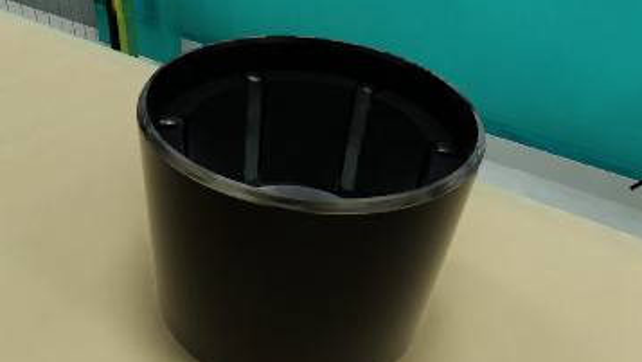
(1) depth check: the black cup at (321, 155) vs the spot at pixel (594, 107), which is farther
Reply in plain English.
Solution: The spot at pixel (594, 107).
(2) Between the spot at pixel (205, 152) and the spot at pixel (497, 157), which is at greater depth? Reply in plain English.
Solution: Probably the spot at pixel (497, 157).
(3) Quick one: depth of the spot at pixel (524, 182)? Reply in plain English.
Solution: Looks like 1564 mm.
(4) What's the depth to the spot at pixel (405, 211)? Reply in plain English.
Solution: Approximately 80 mm.
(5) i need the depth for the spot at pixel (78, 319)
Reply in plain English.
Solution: Depth: 115 mm.
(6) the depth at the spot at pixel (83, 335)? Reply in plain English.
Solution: It's 112 mm away.
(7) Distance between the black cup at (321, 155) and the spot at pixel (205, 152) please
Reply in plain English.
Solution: I'd say 35 mm.
